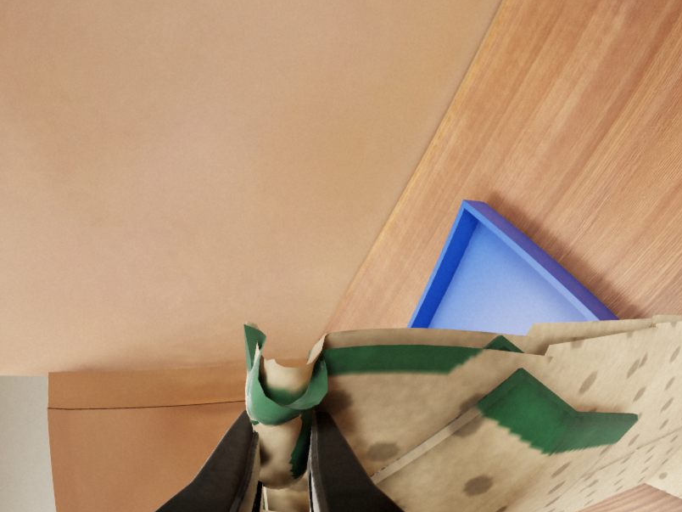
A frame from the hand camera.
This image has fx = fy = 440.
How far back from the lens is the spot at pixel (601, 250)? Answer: 40.4 cm
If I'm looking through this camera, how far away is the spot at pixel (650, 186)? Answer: 35.1 cm
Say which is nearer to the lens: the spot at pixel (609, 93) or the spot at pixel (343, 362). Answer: The spot at pixel (343, 362)
